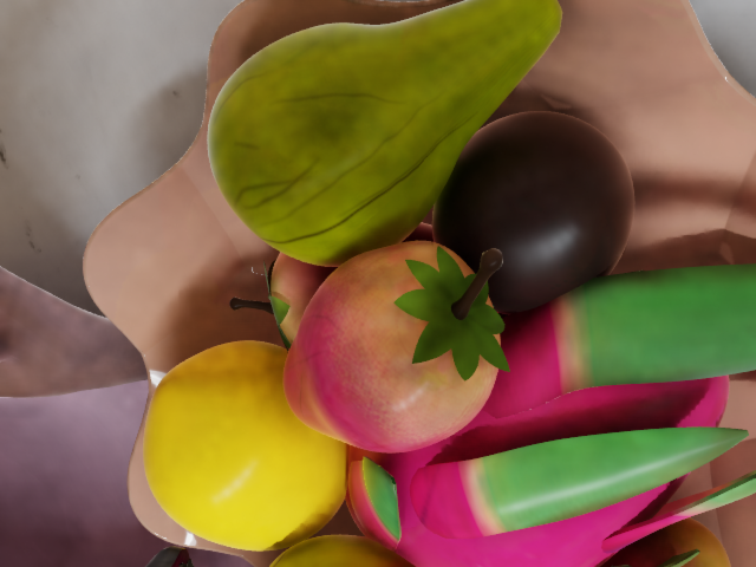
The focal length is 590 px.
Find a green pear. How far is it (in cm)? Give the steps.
Location: (304, 112)
Endpoints: (291, 34), (459, 156)
Span in the image = √((459 - 291)² + (156 - 34)²) = 208 px
Real span ≈ 5.1 cm
Depth = focal length · real span / span in the image = 590 · 5.1 / 208 = 14.5 cm
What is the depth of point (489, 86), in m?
0.145
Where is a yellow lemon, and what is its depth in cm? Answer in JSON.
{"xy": [265, 478], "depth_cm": 17.6}
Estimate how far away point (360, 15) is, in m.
0.168
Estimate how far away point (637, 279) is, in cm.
15.4
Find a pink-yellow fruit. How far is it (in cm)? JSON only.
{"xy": [427, 365], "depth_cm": 13.3}
